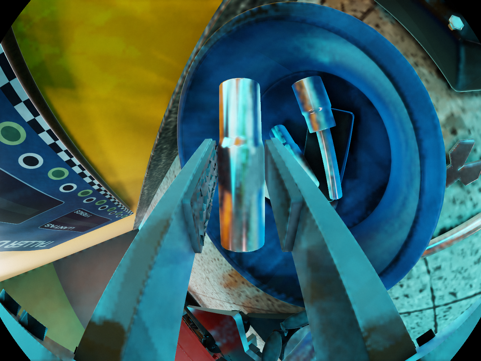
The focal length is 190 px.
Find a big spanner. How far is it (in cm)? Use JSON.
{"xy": [456, 172], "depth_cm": 8.1}
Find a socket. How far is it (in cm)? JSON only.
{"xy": [310, 88], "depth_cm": 12.5}
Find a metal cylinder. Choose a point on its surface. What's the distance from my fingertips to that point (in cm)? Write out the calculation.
Where the fingertips would meet: pixel (241, 157), depth ~ 9.6 cm
Metal cylinder: pixel (238, 161), depth ~ 8.2 cm
Ahead = object depth - fingertip depth = 8.2 - 9.6 = -1.4 cm
Right of the fingertips ~ -0.1 cm
Down from the fingertips ~ 0.3 cm
Distance = sqrt(ahead**2 + right**2 + down**2) = sqrt((-1.4)**2 + (-0.1)**2 + 0.3**2) = 1.4 cm
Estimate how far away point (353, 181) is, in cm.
16.1
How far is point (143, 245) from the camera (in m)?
0.030
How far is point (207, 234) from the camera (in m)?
0.224
